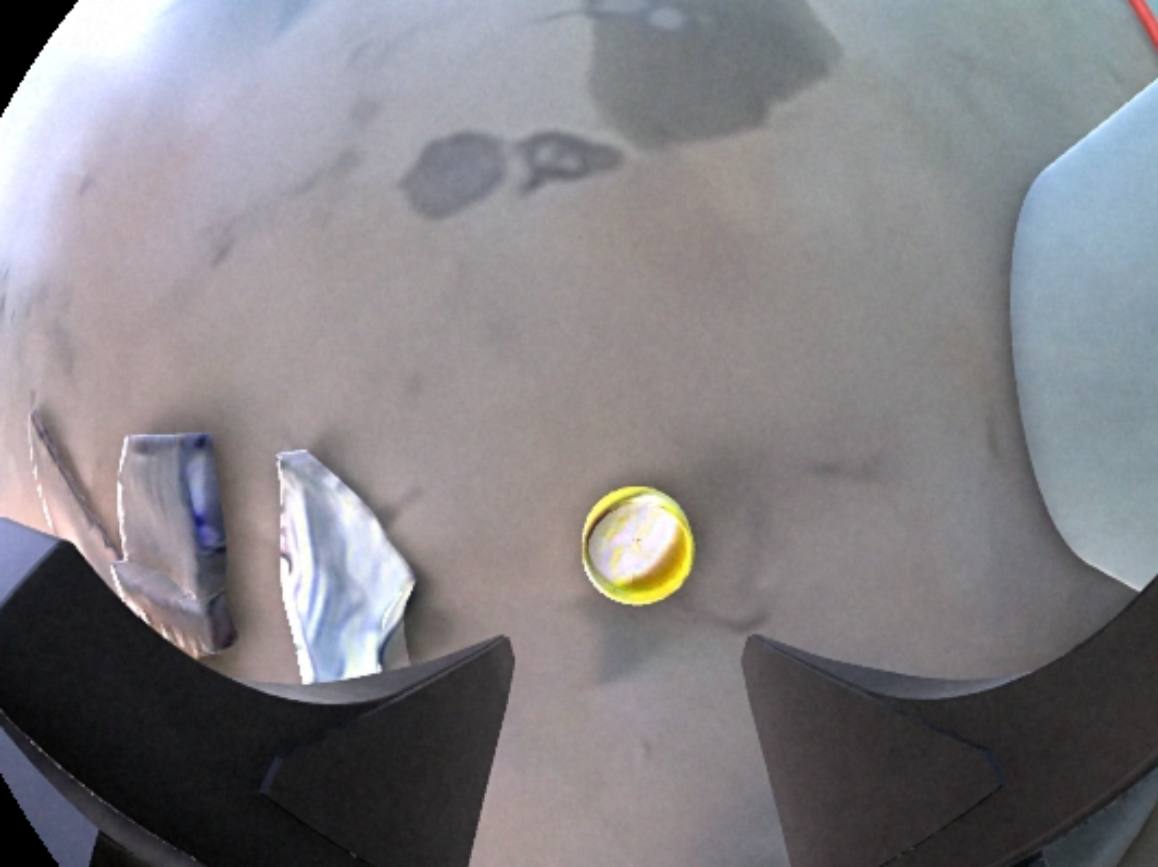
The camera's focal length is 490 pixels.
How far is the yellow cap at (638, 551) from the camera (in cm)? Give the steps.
Actual span ≈ 4.0 cm
Endpoints: (638, 487), (638, 604)
Apparent span = 604 - 487 = 117 px
Depth = focal length × actual span / apparent span = 490 × 4.0 / 117 = 16.8 cm
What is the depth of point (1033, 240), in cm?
14.4
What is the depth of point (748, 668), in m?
0.11
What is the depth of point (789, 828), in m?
0.07
